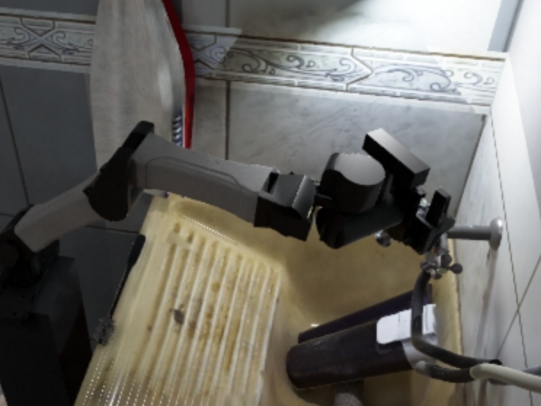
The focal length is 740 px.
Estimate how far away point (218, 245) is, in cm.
149.1
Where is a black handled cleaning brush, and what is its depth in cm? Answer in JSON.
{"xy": [102, 338], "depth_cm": 120.7}
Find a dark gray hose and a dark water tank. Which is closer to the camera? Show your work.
Dark gray hose: at (418, 316), depth: about 112.8 cm
Dark water tank: at (335, 361), depth: about 139.0 cm
Comparison: 112.8 < 139.0
Answer: dark gray hose
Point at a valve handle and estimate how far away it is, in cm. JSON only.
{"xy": [441, 268], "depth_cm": 102.9}
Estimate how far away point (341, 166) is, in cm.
88.6
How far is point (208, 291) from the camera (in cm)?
140.0
